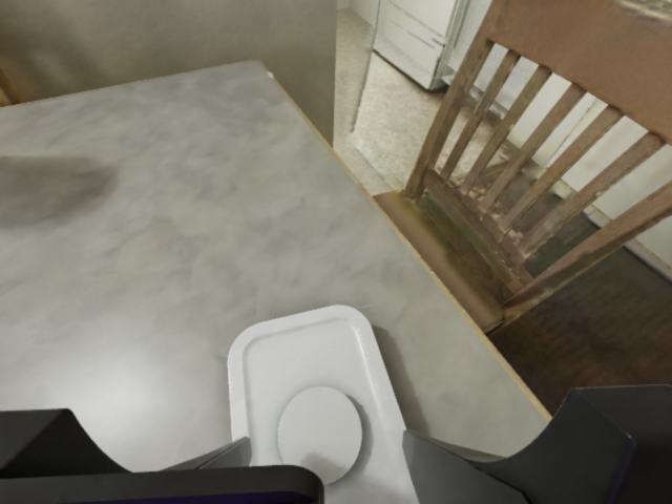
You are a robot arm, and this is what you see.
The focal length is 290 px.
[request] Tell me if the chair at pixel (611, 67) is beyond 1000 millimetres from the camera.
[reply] no
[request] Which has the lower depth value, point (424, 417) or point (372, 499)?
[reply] point (372, 499)
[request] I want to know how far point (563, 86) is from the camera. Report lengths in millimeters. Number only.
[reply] 1345
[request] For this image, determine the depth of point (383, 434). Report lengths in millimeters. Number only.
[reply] 183
